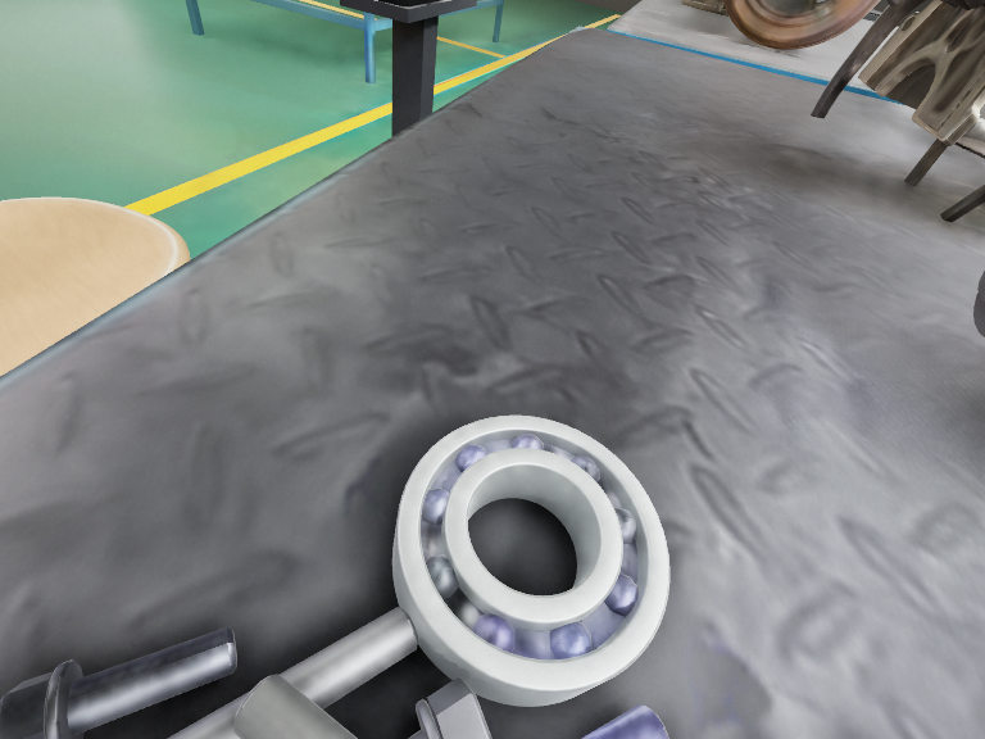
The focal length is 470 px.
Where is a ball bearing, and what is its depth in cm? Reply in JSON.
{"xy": [530, 663], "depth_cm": 7.2}
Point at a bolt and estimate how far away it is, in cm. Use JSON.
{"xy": [55, 702], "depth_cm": 6.3}
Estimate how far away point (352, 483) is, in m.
0.106
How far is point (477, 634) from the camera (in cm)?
7.6
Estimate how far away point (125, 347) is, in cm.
12.3
